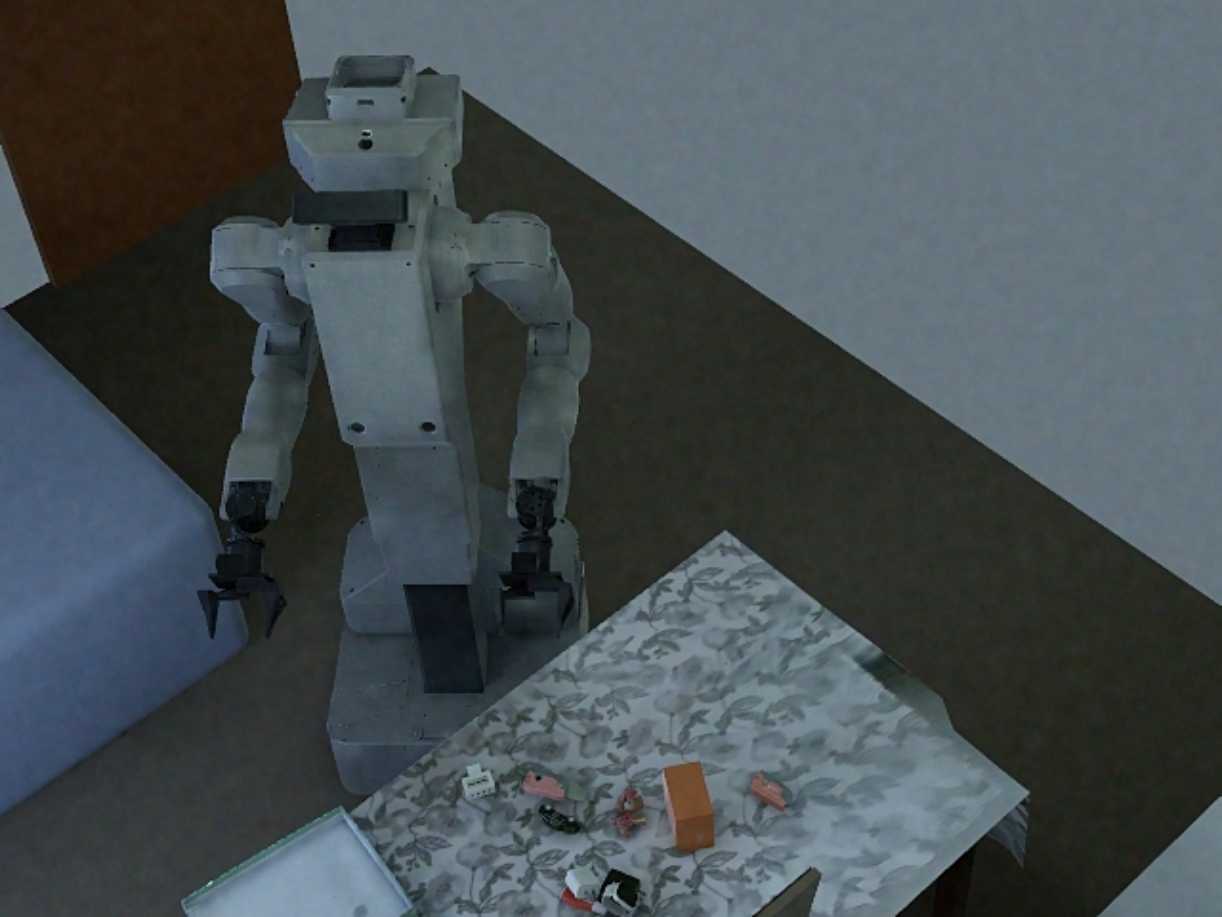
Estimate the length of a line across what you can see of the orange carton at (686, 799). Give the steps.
Actual size ≈ 14.1 cm
Edge pixels: (678, 764), (699, 849)
Size in pixels = sqrt((699 - 678)^2 + (849 - 764)^2) = 88 px
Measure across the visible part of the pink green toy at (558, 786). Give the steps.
Actual size ≈ 10.5 cm
Edge pixels: (525, 778), (586, 794)
Size in pixels = sqrt((586 - 525)^2 + (794 - 778)^2) = 63 px
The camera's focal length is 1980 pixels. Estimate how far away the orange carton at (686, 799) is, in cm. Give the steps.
Distance = focal length * actual size / size in pixels = 1980 * 14.1 / 88 = 317.2 cm
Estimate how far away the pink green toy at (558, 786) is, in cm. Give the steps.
Distance = focal length * actual size / size in pixels = 1980 * 10.5 / 63 = 330.0 cm
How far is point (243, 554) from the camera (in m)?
3.277
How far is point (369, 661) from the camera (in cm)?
408.3
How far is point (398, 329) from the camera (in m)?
3.153
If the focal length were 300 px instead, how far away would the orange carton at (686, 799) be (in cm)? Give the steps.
Distance = focal length * actual size / size in pixels = 300 * 14.1 / 88 = 48.1 cm
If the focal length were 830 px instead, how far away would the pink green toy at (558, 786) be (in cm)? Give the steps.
Distance = focal length * actual size / size in pixels = 830 * 10.5 / 63 = 138.3 cm
